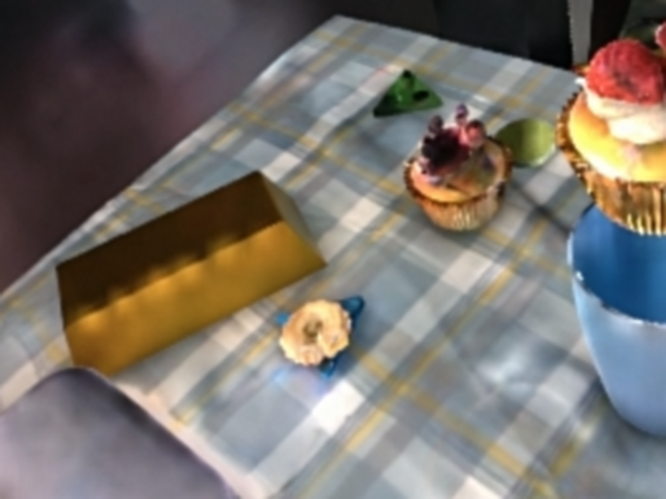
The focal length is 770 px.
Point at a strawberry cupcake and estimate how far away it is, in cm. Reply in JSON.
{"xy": [644, 127], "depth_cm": 24.6}
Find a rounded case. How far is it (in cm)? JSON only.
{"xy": [107, 467], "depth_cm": 37.9}
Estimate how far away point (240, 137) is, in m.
0.612
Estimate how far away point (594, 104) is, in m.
0.259
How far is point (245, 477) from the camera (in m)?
0.398
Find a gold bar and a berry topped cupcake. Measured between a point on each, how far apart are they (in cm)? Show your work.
Gold bar: at (104, 306), depth ≈ 45.0 cm
Berry topped cupcake: at (437, 167), depth ≈ 45.3 cm
Gap in the image plane ≈ 21.0 cm
Depth gap = 45.3 - 45.0 = 0.3 cm
Straight-line distance = √(gap in the image plane² + depth gap²) = √(21.0² + 0.3²) = 21.0 cm
